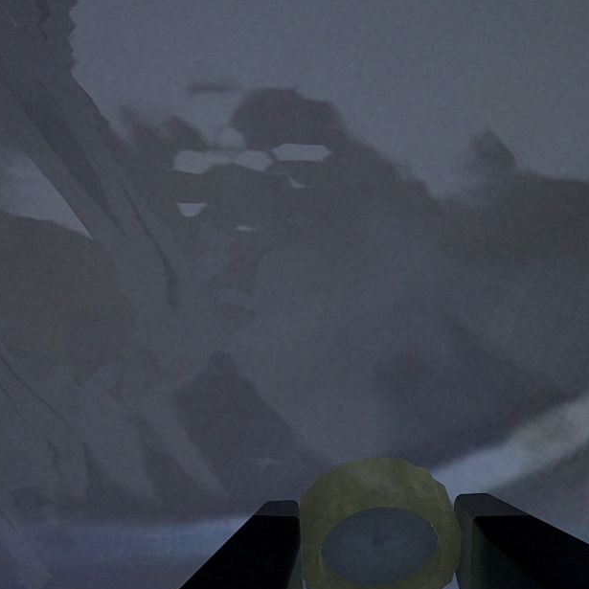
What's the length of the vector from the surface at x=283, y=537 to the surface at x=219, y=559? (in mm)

9 mm

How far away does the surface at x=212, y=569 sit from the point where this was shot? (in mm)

81 mm

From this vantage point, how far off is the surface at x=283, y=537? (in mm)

90 mm

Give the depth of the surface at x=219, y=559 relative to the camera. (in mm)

84 mm

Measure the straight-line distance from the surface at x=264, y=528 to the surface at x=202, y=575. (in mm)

14 mm

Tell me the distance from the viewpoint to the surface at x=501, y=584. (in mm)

86 mm

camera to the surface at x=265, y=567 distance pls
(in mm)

81 mm

